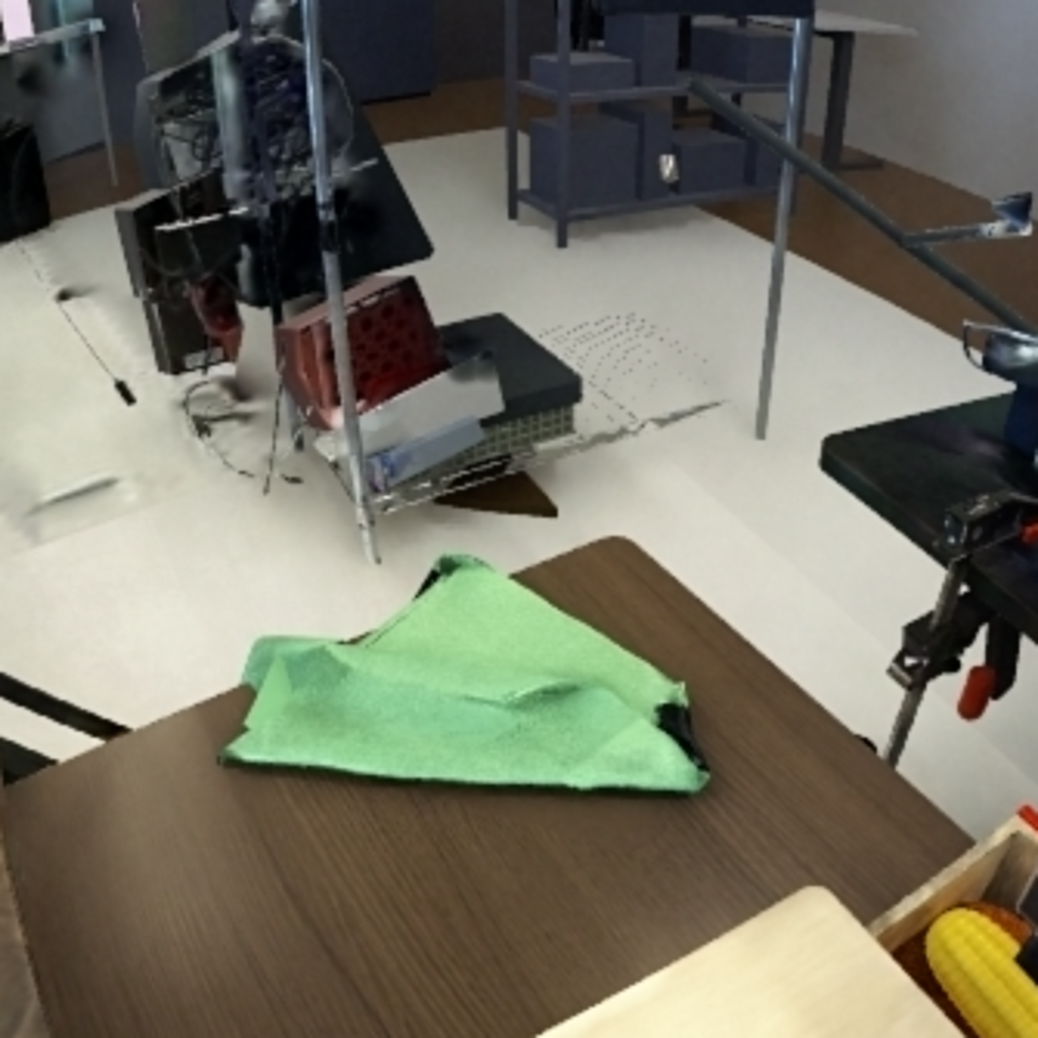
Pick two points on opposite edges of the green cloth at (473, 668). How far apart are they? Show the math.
Real size ~ 25.5 cm
Edge pixels: (251, 652), (684, 684)
Size in pixels = sqrt((684 - 251)**2 + (684 - 652)**2) = 434 px
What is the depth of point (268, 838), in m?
0.45
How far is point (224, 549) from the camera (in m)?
1.76
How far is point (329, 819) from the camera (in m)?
0.46
